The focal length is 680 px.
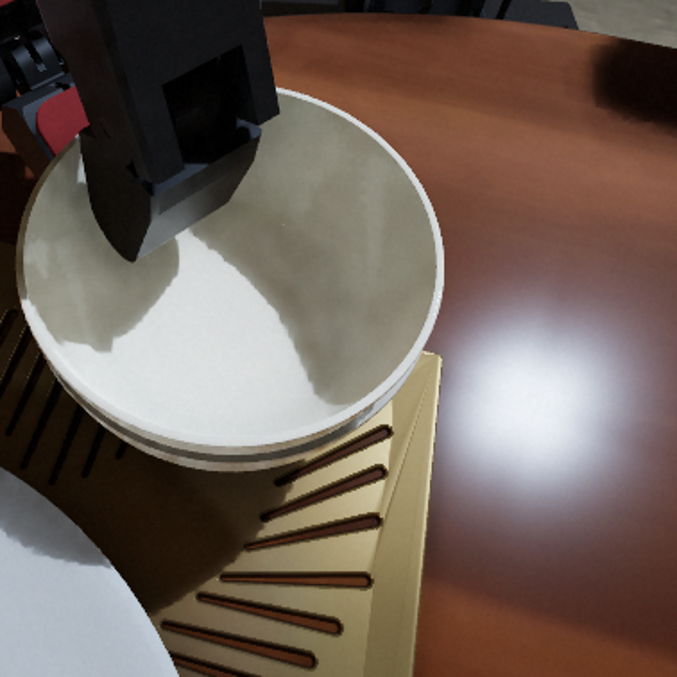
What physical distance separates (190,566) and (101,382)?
6.4 centimetres

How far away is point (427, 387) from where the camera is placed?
0.856 feet

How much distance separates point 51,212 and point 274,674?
149 mm

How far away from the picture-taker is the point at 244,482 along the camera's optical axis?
0.23m

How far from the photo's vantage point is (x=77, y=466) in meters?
0.22

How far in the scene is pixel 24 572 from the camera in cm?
18.5

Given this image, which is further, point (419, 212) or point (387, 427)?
point (387, 427)

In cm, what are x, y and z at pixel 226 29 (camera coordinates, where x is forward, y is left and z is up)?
(14.7, 2.6, 7.1)

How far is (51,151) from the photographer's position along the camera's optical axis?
21.0 cm

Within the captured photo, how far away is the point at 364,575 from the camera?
9.05 inches

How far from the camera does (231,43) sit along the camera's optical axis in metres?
0.15

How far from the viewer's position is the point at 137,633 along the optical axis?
18.2 centimetres

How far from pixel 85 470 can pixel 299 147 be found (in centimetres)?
13.0

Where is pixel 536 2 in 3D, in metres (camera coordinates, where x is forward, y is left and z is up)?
(1.026, -0.288, 0.503)

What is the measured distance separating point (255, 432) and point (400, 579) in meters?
0.07
